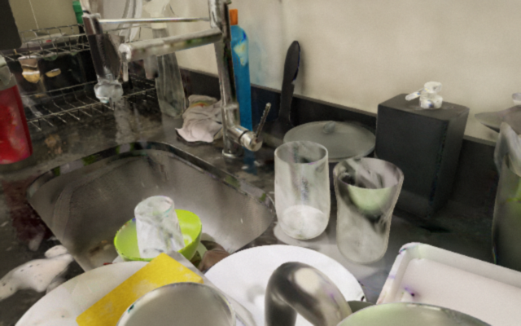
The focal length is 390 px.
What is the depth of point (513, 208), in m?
0.391
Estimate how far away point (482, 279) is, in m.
0.396
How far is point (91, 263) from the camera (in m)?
0.737
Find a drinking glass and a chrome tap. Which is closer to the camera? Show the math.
Drinking glass: pixel (297, 181), depth ≈ 46.2 cm
Chrome tap: pixel (141, 49), depth ≈ 53.5 cm
Compare the depths: 46.2 < 53.5
Closer: drinking glass
